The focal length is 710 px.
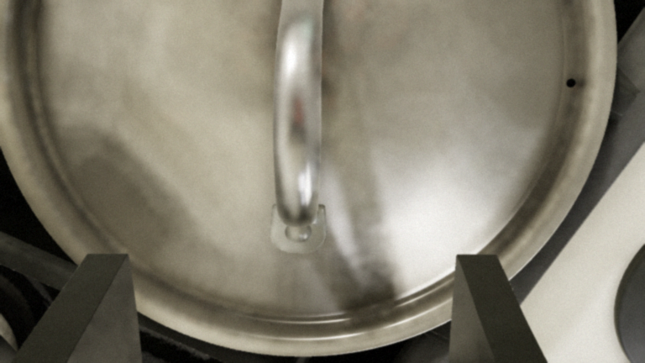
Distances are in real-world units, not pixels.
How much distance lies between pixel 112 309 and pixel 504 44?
153 millimetres

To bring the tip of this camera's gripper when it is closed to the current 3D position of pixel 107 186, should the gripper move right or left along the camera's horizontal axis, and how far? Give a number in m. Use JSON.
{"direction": "left", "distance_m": 0.067}

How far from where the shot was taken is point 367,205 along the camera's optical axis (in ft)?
0.76

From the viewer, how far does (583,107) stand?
22.6 cm

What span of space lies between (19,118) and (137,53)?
4.7cm

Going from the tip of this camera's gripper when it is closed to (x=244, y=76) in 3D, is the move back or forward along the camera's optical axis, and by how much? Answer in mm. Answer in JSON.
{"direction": "forward", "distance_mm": 86}

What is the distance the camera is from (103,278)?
0.358 feet

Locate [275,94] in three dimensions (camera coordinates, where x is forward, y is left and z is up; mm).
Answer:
(174, 12, 21)

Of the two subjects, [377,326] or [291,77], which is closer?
[291,77]

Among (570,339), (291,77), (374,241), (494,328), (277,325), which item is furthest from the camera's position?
(570,339)

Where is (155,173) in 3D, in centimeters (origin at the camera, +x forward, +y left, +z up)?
(22.9, 5.4, 0.3)

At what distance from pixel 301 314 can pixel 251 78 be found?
9.6 centimetres

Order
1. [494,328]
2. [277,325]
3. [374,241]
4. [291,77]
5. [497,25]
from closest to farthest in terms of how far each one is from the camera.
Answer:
[494,328] < [291,77] < [497,25] < [374,241] < [277,325]

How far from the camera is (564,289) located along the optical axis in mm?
302

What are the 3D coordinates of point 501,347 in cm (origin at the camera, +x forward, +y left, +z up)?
(9.2, -2.3, -2.1)

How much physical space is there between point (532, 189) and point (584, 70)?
0.04 metres

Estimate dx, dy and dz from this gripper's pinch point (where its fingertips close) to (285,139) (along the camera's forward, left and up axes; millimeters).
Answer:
(50, 4, 30)

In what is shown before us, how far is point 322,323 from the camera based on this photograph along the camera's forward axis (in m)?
0.26

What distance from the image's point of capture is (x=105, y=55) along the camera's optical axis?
0.22 m

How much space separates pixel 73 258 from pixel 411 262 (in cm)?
11.6

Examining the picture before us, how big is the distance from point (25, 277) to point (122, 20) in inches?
6.66

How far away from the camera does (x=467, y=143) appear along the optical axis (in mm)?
226

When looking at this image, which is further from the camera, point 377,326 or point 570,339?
point 570,339

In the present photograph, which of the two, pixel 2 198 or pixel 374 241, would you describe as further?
pixel 2 198

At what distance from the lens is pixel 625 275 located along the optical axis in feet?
0.97

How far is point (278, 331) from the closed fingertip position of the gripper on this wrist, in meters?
0.14

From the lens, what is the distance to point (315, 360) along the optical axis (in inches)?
12.45
